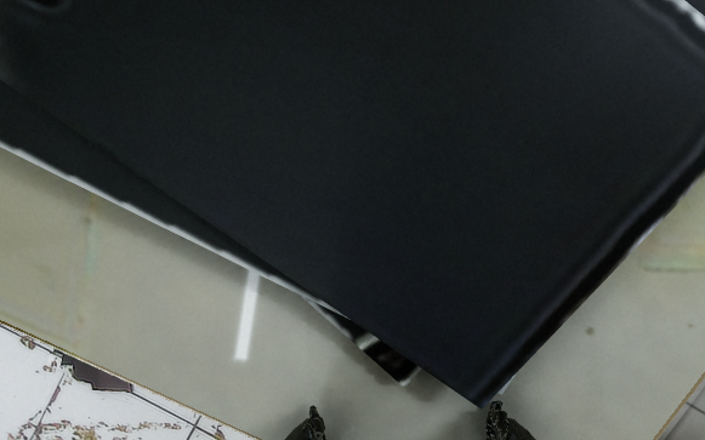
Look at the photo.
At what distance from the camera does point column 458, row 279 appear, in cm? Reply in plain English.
Point column 458, row 279 is at a depth of 7.5 centimeters.

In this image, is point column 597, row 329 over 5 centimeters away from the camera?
Yes.

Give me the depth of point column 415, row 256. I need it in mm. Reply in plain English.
The range from the camera to point column 415, row 256 is 75 millimeters.

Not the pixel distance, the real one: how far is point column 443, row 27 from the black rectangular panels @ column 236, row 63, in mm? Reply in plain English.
The Euclidean distance from point column 443, row 27 to the black rectangular panels @ column 236, row 63 measures 36 millimeters.

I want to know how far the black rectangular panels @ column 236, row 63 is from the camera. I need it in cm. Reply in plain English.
The distance between the lens and the black rectangular panels @ column 236, row 63 is 7.3 centimeters.

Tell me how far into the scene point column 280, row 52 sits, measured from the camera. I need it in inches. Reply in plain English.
In camera coordinates, point column 280, row 52 has a depth of 2.8 inches.

